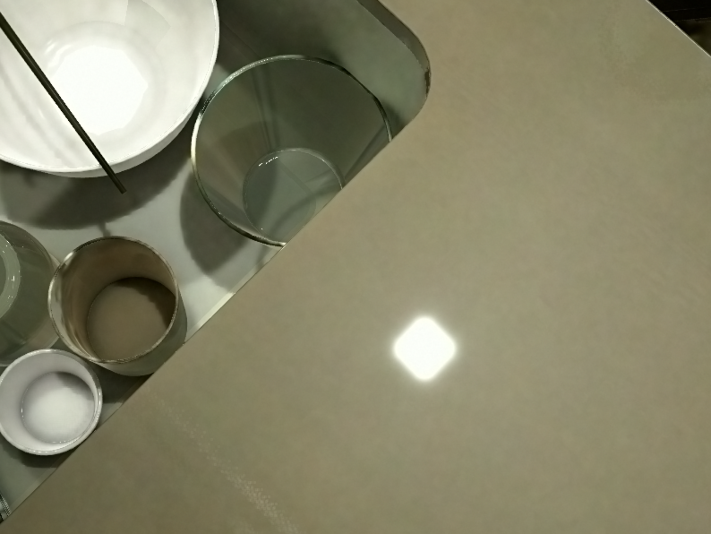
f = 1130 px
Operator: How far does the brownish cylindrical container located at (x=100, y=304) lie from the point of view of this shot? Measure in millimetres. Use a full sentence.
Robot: The depth of the brownish cylindrical container located at (x=100, y=304) is 730 mm.
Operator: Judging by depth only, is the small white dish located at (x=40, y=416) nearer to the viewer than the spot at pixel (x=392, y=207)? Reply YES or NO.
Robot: NO.
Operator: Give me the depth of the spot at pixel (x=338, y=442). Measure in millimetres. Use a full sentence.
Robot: Relative to the camera, the spot at pixel (x=338, y=442) sits at a depth of 501 mm.
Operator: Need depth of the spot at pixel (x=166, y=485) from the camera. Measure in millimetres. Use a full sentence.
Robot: The spot at pixel (x=166, y=485) has a depth from the camera of 494 mm.
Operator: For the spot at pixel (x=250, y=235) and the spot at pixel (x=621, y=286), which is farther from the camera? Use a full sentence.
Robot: When the spot at pixel (x=250, y=235) and the spot at pixel (x=621, y=286) are compared by camera distance, the farther is the spot at pixel (x=250, y=235).
